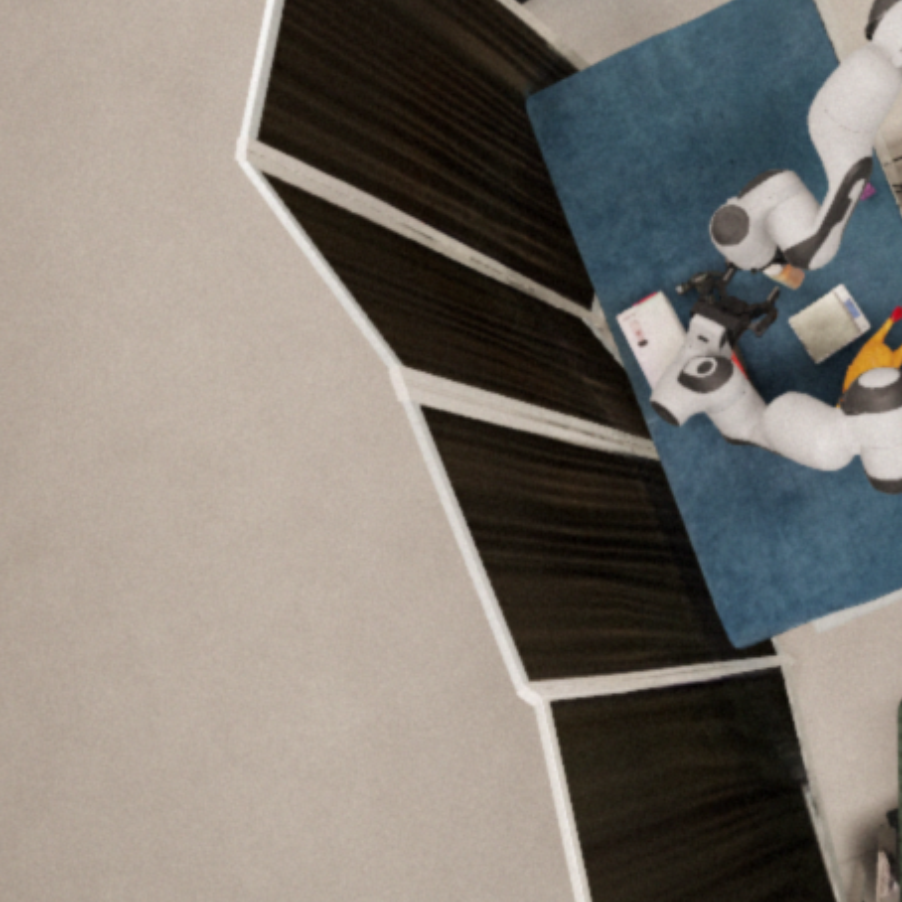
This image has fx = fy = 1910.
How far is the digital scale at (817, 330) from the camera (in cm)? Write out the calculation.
True size ≈ 12.0 cm
Opposite edges: (802, 341), (856, 306)
Size in pixels = √((856 - 802)² + (341 - 306)²) = 64 px
Distance = focal length · true size / size in pixels = 1910 · 12.0 / 64 = 358.1 cm
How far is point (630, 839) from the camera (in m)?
2.936
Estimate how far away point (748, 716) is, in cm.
381.0
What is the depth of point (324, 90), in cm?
316.0
